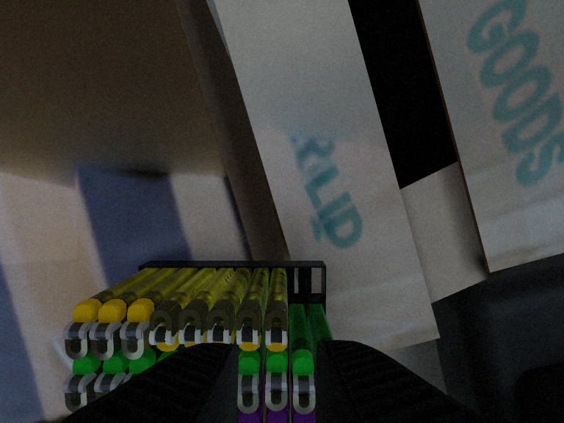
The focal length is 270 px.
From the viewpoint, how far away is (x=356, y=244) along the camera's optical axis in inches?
8.34

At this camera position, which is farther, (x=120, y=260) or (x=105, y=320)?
(x=120, y=260)

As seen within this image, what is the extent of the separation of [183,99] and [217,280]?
4.92 inches

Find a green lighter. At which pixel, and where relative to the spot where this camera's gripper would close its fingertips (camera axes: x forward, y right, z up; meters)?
(304, 363), offset (0.037, 0.011, -0.017)

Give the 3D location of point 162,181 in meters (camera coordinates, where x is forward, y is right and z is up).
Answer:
(0.189, -0.084, 0.021)

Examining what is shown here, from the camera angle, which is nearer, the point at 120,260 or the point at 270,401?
the point at 270,401

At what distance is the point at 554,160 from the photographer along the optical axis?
19.5 cm

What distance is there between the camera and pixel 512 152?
0.637 feet

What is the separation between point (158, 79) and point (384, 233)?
0.648 ft

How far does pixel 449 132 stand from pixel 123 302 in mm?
331

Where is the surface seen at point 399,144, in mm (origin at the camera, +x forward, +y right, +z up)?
(294, 128, 73)

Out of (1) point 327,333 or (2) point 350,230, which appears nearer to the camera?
(1) point 327,333

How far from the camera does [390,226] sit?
0.685 ft

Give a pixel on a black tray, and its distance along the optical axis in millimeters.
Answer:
(301, 297), 185 millimeters

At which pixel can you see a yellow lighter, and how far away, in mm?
(244, 333), 113 mm

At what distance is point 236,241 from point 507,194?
0.198 m

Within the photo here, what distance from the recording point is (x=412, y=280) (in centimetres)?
21.0

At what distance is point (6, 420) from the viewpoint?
203 mm

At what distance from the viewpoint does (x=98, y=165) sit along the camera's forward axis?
190 mm

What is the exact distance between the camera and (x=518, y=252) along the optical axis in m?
0.197
